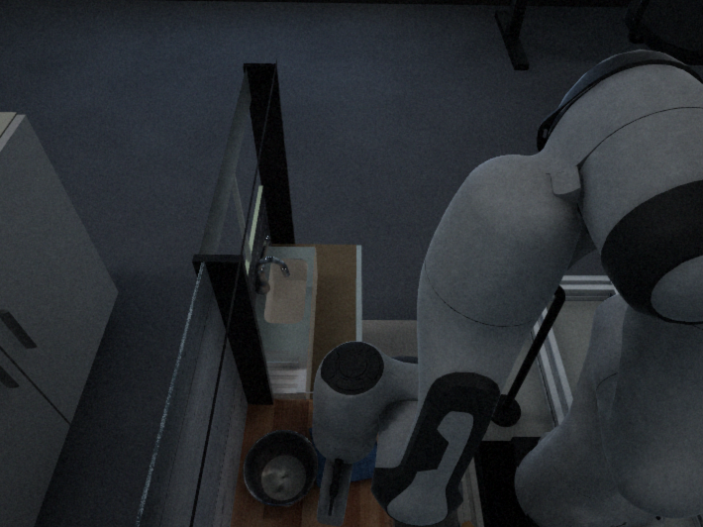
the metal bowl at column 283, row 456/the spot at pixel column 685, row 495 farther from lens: metal bowl at column 283, row 456
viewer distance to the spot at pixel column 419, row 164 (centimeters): 219
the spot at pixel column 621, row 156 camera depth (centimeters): 34
